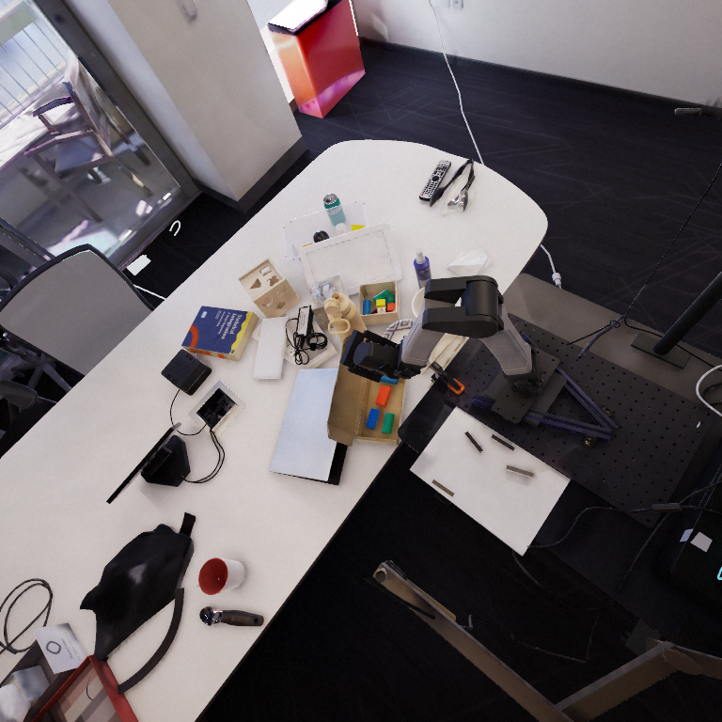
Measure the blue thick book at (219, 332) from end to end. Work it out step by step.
Real size ~ 19.3 cm
Opposite edges: (215, 357), (225, 308)
Size in the image = sqrt((225 - 215)**2 + (357 - 308)**2) = 50 px
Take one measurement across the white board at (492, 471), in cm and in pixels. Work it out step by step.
Real size ~ 20.0 cm
Opposite edges: (465, 513), (512, 442)
Size in the image = sqrt((512 - 465)**2 + (513 - 442)**2) = 85 px
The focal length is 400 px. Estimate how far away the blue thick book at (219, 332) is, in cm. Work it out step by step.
Depth = focal length * real size / size in the image = 400 * 19.3 / 50 = 154.4 cm
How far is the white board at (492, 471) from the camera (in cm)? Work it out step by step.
Depth = focal length * real size / size in the image = 400 * 20.0 / 85 = 94.1 cm
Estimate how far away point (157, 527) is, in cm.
122.3
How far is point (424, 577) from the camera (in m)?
1.664
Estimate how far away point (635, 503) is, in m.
0.835
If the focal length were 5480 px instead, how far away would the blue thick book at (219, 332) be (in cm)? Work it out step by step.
Depth = focal length * real size / size in the image = 5480 * 19.3 / 50 = 2115.3 cm
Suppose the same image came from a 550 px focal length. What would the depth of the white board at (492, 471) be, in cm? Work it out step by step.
Depth = focal length * real size / size in the image = 550 * 20.0 / 85 = 129.4 cm
